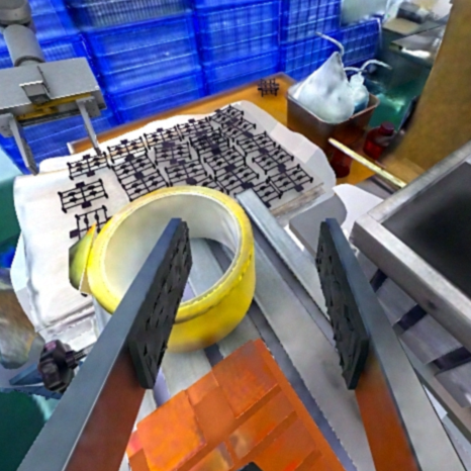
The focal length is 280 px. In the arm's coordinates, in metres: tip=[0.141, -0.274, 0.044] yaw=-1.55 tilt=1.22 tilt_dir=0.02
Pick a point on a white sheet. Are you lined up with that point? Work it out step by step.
White sheet: at (37, 224)
Spot straight below the gripper: (257, 321)
Error right in the image ≈ -0.320 m
Error up in the image ≈ 0.176 m
Image right, in the arm's axes = (cos(yaw), sin(yaw)) = (cos(-1.55), sin(-1.55)) = (0.021, -1.000)
Image up, in the arm's axes = (-sin(yaw), cos(yaw)) = (1.000, 0.021)
Move = error right × image right + error up × image up = -0.320 × (0.021, -1.000) + 0.176 × (1.000, 0.021) = (0.169, 0.324) m
Goal = tip + move = (0.141, -0.274) + (0.169, 0.324) = (0.310, 0.050) m
Distance to move = √(0.169² + 0.324²) = 0.365 m
Lined up (within 0.02 m)? 0.365 ≥ 0.02, so no
